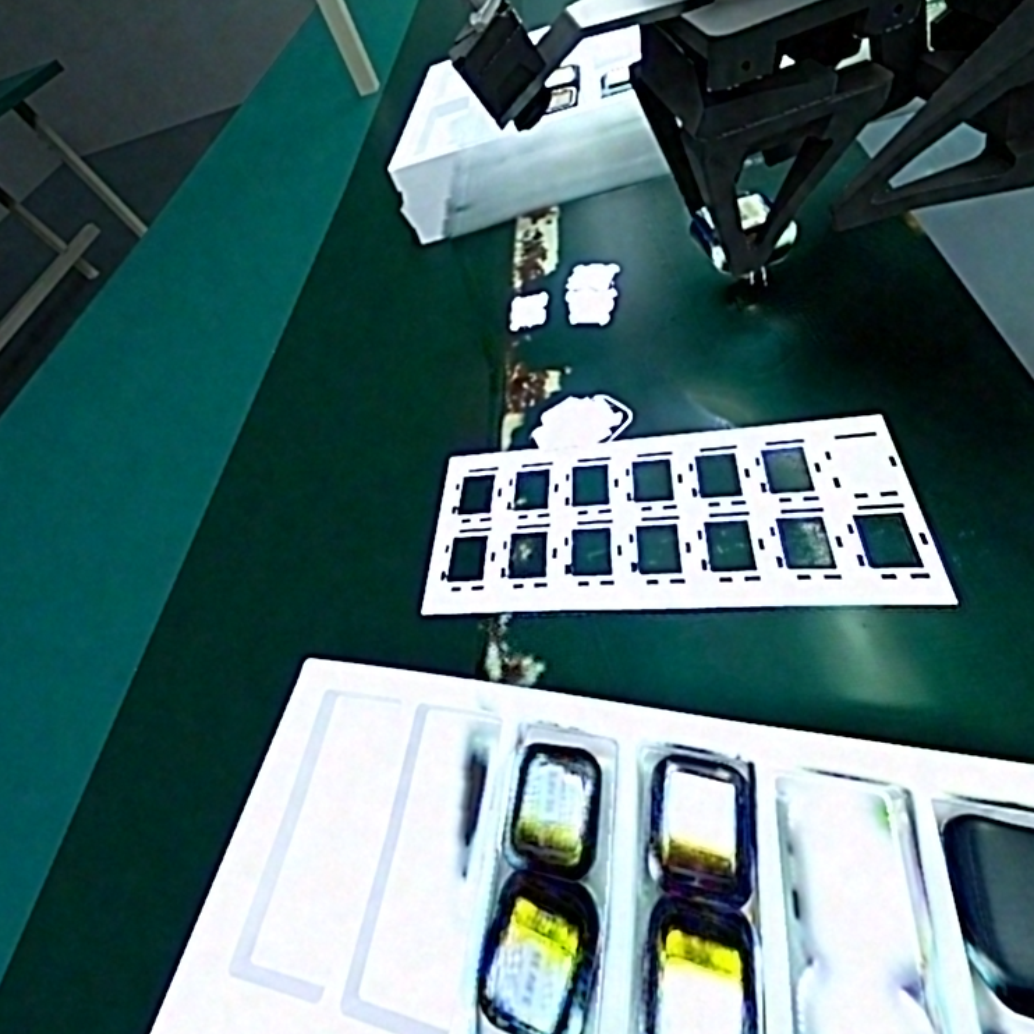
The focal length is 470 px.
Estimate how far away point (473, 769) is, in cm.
23.0
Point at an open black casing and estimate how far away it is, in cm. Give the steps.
Location: (719, 860)
Opposite edges: (649, 830), (753, 834)
Size in the image = √((753 - 649)² + (834 - 830)²) = 104 px
True size ≈ 4.1 cm
Depth = focal length · true size / size in the image = 470 · 4.1 / 104 = 18.5 cm
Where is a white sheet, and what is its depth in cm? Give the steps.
Location: (866, 461)
Opposite edges: (440, 518), (918, 509)
Size in the image = √((918 - 440)² + (518 - 509)²) = 478 px
True size ≈ 28.1 cm
Depth = focal length · true size / size in the image = 470 · 28.1 / 478 = 27.6 cm
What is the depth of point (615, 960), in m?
0.175
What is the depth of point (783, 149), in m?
0.244
